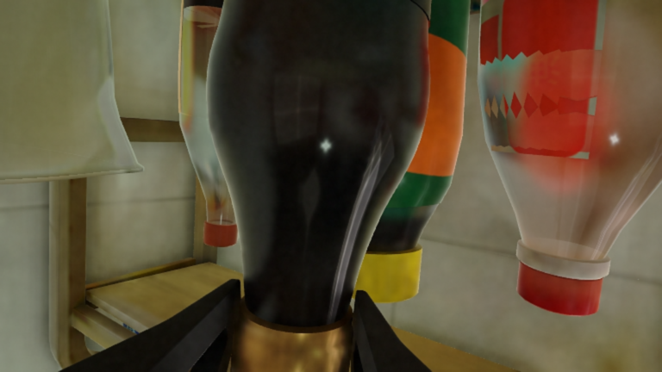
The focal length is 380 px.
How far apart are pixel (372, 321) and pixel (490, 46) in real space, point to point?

12.4 cm

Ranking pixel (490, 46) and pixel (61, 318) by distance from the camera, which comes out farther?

pixel (61, 318)

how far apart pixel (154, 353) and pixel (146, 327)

21.7 cm

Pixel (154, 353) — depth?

6.9 cm

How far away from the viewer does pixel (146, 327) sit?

25.4 cm

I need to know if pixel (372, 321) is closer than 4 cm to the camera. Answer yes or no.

no

